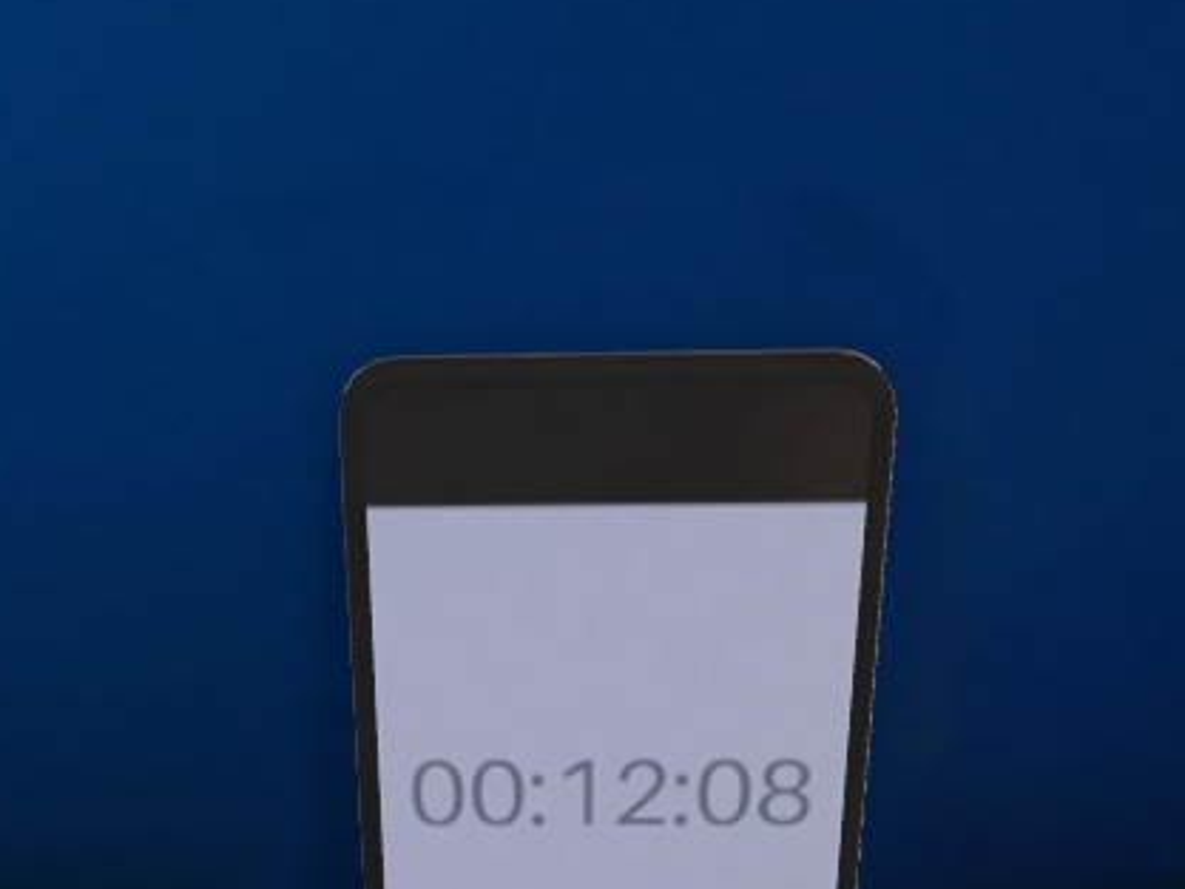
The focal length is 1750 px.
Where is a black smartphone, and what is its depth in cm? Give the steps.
Pixel: (529, 580)
Edge pixels: (358, 813), (863, 813)
Span in the image = 863 - 358 = 505 px
True span ≈ 7.4 cm
Depth = focal length * true span / span in the image = 1750 * 7.4 / 505 = 25.6 cm
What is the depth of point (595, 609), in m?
0.242
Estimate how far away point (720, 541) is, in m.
0.237
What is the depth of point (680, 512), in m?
0.236
